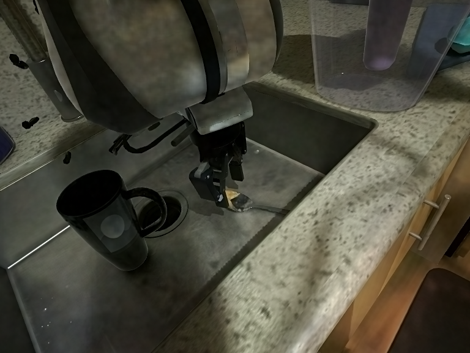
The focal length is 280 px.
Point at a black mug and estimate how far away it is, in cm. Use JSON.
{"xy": [103, 211], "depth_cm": 35.9}
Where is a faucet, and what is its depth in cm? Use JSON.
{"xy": [28, 35], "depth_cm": 44.1}
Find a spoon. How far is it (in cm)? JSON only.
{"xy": [246, 203], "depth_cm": 52.4}
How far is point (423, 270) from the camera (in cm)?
107.4
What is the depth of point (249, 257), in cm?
27.9
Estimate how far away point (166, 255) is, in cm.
48.0
